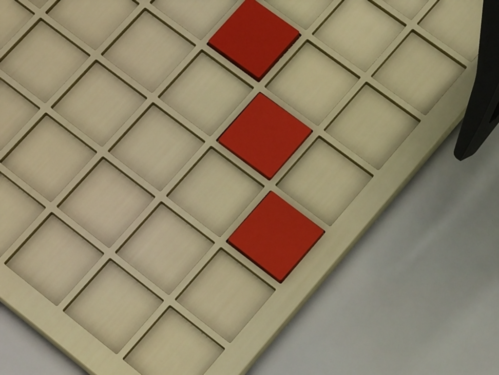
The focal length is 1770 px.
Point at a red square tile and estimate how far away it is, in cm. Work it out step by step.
Pixel: (279, 226)
Edge pixels: (248, 215), (303, 258)
Span in the image = √((303 - 248)² + (258 - 215)²) = 70 px
True span ≈ 2.6 cm
Depth = focal length · true span / span in the image = 1770 · 2.6 / 70 = 65.7 cm
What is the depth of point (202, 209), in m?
0.668
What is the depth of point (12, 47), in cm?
69.5
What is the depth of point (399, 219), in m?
0.671
